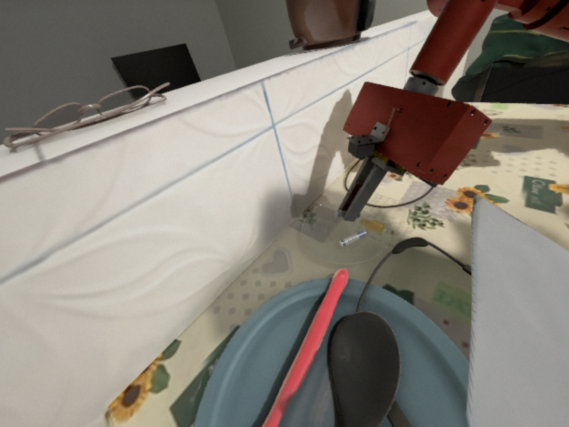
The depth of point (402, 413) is 193 millimeters.
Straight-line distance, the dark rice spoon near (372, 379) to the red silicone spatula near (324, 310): 73 millimeters.
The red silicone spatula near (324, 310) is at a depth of 258 millimeters.
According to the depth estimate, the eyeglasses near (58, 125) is 228 millimeters from the camera.
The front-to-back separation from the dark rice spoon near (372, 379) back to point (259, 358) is 48 millimeters.
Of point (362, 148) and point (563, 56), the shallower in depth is point (362, 148).
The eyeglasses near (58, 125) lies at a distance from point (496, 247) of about 396 millimeters.
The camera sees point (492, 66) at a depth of 734 millimeters.
